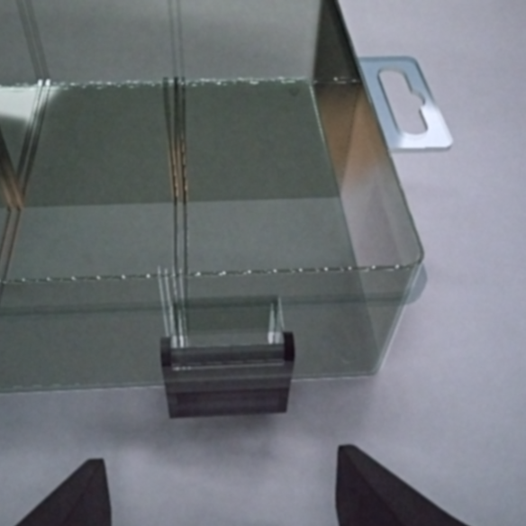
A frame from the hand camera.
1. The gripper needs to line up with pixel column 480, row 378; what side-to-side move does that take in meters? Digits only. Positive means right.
0.063
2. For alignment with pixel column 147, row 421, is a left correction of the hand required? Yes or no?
yes
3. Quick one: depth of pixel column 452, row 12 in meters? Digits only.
0.262
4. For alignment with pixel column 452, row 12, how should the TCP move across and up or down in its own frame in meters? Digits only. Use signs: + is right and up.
[0.105, 0.077]
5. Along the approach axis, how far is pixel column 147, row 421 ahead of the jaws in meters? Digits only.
0.030
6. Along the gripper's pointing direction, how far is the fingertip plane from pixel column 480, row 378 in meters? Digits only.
0.036
